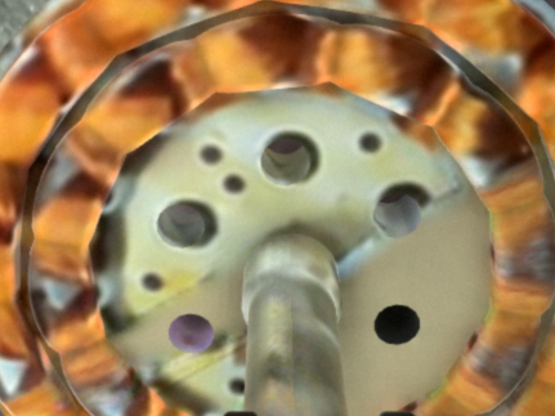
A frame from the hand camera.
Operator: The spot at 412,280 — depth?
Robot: 6.8 inches
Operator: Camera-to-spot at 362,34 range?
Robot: 6.0 inches
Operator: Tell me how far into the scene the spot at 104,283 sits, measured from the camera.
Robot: 6.8 inches
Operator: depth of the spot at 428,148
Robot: 6.4 inches
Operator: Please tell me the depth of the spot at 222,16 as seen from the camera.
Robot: 6.0 inches
